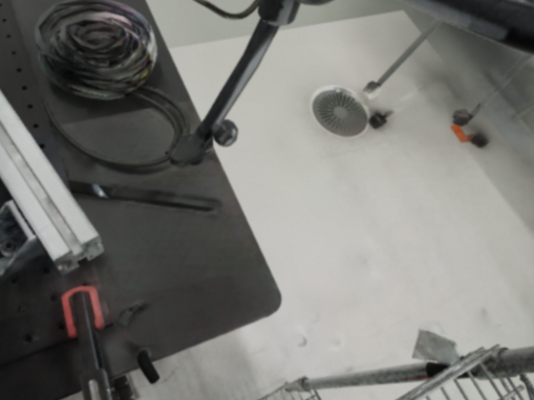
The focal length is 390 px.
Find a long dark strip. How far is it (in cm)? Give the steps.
Pixel: (172, 201)
Opposite edges: (69, 186), (216, 208)
Apparent size = √((216 - 69)² + (208 - 186)²) = 149 px
Real size ≈ 14.6 cm
Distance = focal length × real size / apparent size = 390 × 14.6 / 149 = 38.2 cm
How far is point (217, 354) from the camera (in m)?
1.069
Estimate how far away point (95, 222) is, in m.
0.376
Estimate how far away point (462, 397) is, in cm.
115.3
